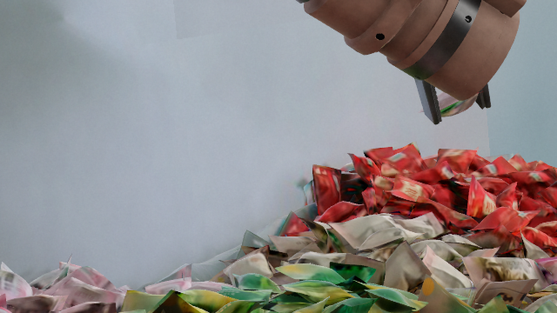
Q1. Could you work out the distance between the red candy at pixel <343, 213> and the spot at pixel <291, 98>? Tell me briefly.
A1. ~0.6 ft

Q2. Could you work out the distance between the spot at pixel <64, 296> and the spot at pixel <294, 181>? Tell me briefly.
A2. ~1.8 ft

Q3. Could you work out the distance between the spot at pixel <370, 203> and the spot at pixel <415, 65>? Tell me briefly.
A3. ~3.0 ft

